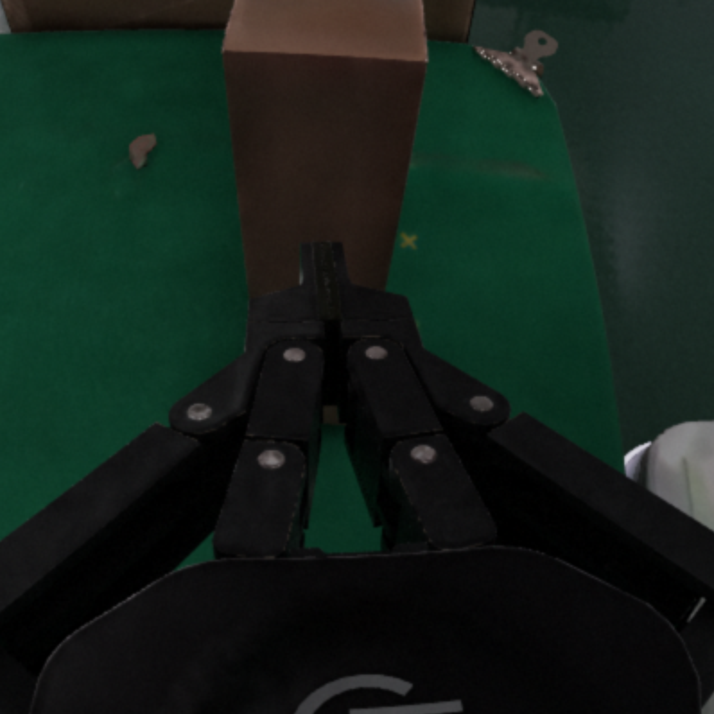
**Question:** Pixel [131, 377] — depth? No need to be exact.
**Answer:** 0.37 m

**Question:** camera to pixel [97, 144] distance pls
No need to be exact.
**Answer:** 0.45 m

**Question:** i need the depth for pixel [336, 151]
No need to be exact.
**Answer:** 0.18 m

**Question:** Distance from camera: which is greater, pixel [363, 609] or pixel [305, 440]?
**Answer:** pixel [305, 440]

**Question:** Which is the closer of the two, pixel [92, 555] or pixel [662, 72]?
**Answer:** pixel [92, 555]

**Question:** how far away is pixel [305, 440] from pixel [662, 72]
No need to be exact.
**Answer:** 1.95 m

